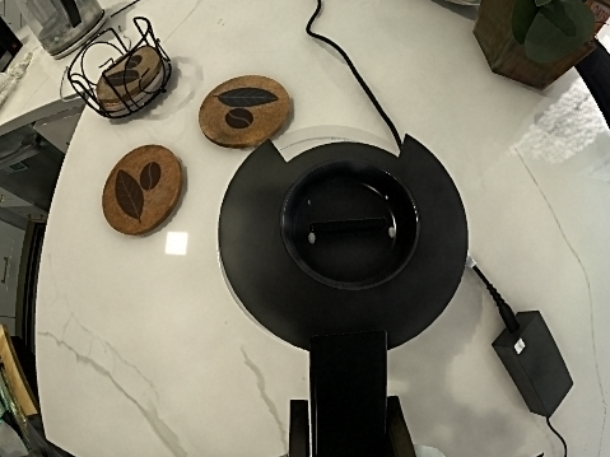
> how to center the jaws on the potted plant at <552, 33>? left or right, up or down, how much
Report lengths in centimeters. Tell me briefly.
24cm right and 23cm up in the end effector's frame.
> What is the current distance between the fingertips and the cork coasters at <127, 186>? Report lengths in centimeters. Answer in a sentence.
I estimate 27cm.
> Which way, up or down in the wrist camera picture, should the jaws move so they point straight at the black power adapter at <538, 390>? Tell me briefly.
Down in the wrist-cam view.
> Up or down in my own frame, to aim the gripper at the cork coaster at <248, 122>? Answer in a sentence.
In the gripper's frame, the vertical direction toward the cork coaster at <248, 122> is up.
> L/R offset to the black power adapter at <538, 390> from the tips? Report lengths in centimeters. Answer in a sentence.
My estimate is 19cm right.
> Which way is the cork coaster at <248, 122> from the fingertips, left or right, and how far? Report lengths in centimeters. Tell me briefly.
7cm left or so.
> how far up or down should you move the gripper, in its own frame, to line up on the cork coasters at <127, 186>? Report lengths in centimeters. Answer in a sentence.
For the arm to point straight at the cork coasters at <127, 186>, its up/down shift in the gripper's own frame is 5cm up.
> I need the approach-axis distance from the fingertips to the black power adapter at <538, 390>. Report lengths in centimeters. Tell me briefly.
3cm from the fingertips.
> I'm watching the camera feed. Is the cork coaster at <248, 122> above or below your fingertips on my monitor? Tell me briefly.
In the image, the cork coaster at <248, 122> is above the fingertips.
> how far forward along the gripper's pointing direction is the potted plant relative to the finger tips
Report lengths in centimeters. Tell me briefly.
15cm along the approach axis.
